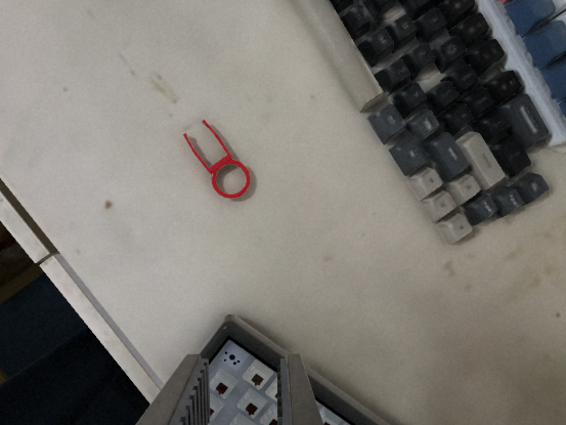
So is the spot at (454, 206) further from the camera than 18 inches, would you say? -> Nope
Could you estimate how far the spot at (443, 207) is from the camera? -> 8.7 inches
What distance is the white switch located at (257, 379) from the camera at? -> 7.5 inches
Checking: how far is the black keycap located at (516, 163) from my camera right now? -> 8.9 inches
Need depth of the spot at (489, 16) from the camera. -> 8.6 inches
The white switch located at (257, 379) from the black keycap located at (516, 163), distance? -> 9.1 inches
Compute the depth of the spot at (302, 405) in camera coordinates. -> 3.0 inches
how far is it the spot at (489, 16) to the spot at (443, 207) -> 5.0 inches
